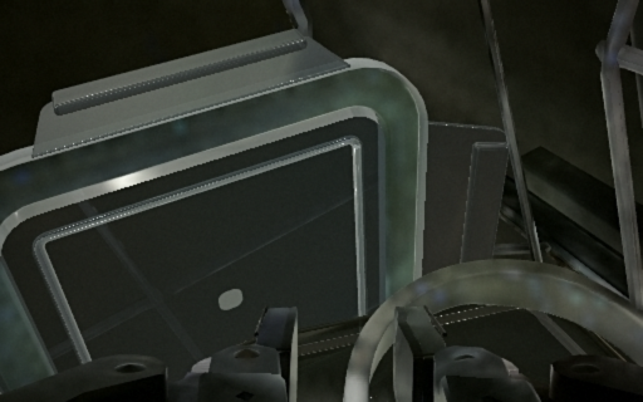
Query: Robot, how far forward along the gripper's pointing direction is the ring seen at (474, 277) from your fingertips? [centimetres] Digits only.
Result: 3.3
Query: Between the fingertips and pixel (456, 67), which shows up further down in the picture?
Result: the fingertips
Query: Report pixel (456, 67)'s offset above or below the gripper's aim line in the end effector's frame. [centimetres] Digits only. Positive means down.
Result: -9.2
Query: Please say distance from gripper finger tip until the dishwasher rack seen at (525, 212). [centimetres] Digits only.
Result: 9.4
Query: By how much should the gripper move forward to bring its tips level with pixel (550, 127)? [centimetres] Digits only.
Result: 11.7
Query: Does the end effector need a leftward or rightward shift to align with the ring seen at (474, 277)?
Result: right
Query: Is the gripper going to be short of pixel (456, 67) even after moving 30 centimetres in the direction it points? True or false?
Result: false
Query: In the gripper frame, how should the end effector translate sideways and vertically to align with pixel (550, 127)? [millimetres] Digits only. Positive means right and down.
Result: (90, -58)
